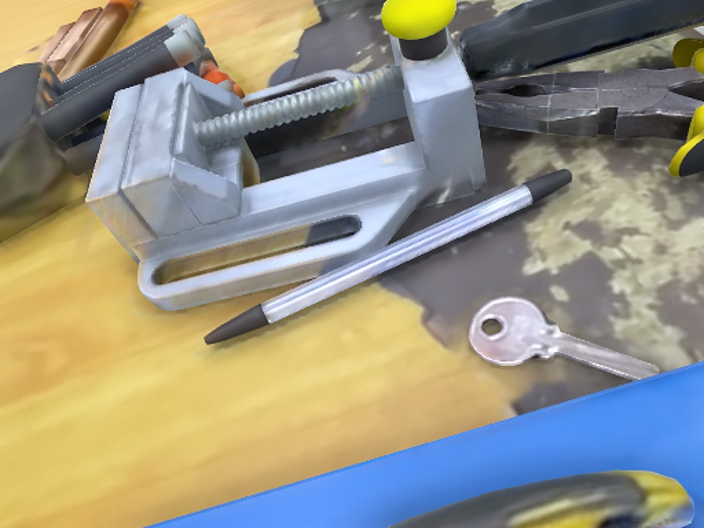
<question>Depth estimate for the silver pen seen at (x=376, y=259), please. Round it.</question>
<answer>19cm</answer>
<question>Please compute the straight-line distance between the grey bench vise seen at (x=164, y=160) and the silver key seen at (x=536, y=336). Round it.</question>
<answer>13cm</answer>
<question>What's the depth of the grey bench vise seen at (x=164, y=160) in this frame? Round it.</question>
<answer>19cm</answer>
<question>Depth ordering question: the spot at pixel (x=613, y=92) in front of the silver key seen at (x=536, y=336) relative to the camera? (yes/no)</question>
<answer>No</answer>
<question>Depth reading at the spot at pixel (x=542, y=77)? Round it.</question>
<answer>21cm</answer>
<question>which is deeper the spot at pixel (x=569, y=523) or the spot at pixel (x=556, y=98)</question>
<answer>The spot at pixel (x=556, y=98)</answer>
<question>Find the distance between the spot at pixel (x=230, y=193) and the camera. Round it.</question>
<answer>20cm</answer>
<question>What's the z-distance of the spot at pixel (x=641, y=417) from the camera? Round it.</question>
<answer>12cm</answer>
